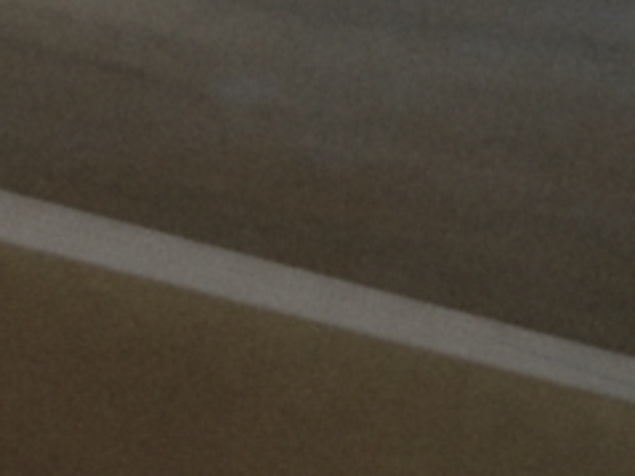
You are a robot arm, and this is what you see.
Input: What's the distance from my viewpoint to pixel (511, 97)? Roughly is fine.
Output: 8 in
Input: How much distance separates the camera from pixel (357, 445)? Roughly is fine.
Output: 4 in
Input: What depth would a depth sensor at the camera report for pixel (450, 174)? Roughly is fine.
Output: 8 in
Input: Depth to pixel (575, 6), please. Roughly is fine.
Output: 8 in
Input: please estimate depth for pixel (378, 232)
Roughly is fine.
Output: 8 in
Input: Checking: how far is pixel (123, 59) from my camera right now? Roughly is fine.
Output: 8 in
